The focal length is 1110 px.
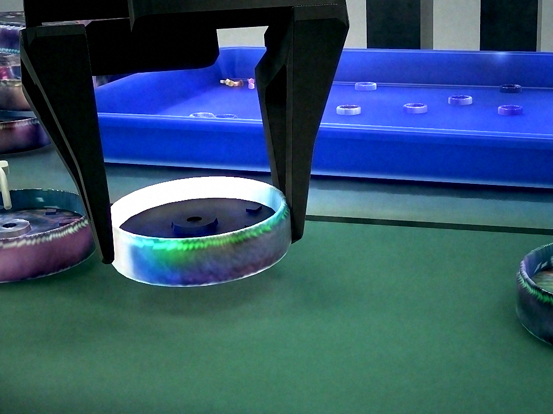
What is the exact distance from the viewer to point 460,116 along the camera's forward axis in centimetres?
61.7

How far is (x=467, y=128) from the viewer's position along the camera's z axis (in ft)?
1.92

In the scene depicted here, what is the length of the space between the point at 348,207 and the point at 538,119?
185 mm

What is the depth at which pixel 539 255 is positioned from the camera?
0.37 metres

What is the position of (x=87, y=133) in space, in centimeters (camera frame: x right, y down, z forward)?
(-6.1, -2.3, 35.6)

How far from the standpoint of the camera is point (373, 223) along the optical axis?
447 millimetres

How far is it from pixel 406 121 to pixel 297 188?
24.4 cm

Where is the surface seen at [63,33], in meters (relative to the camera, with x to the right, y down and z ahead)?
(-0.067, -0.055, 0.348)

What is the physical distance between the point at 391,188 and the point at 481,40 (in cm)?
44.9

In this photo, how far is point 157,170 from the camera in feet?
1.76

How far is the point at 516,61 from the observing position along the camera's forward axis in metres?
0.70

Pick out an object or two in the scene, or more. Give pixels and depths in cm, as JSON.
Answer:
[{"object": "small purple-blue ring", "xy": [517, 109], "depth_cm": 61.5}]

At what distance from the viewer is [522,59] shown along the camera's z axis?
2.297 ft

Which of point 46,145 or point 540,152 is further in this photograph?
point 46,145

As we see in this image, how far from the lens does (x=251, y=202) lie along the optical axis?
15.86 inches

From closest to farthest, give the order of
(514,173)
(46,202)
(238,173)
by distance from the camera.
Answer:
(46,202)
(514,173)
(238,173)

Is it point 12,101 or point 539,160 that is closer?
point 539,160

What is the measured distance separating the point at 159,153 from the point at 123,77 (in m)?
0.13
